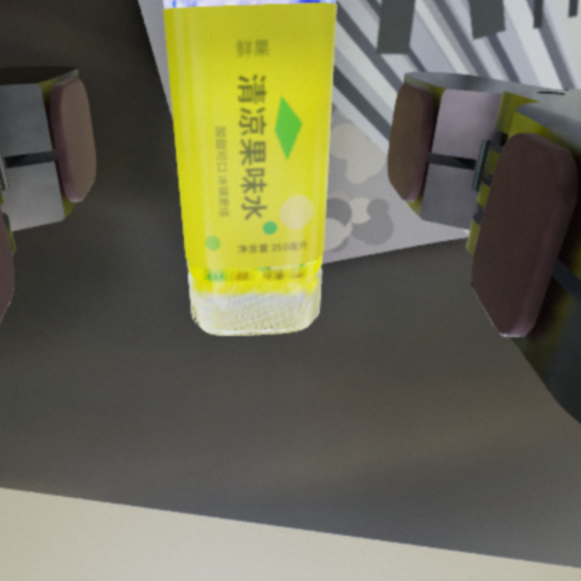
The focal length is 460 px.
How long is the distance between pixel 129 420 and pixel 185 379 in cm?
4.8

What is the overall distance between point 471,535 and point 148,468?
0.247 meters

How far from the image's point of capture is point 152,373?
26.7 centimetres

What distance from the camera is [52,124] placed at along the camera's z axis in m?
0.101

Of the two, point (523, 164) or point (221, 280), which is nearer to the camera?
point (523, 164)

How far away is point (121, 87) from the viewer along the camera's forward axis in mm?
187

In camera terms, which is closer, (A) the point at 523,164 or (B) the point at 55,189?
(A) the point at 523,164

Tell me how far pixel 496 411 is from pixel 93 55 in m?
0.303

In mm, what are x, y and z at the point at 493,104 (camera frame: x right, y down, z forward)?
(45, -42, 102)

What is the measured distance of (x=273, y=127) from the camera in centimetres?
14.4

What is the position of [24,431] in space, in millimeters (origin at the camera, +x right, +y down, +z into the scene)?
(-164, 86, 280)

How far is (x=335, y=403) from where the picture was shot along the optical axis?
292 mm

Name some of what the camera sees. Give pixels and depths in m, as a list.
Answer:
- yellow bottle (225,39): 0.129 m

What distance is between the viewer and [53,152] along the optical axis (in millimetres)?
110

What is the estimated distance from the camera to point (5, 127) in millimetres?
94

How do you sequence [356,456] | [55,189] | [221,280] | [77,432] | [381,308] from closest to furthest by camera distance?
[55,189]
[221,280]
[381,308]
[77,432]
[356,456]

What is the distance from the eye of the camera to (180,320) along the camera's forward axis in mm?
251

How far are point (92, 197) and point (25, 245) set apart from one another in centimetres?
4.4
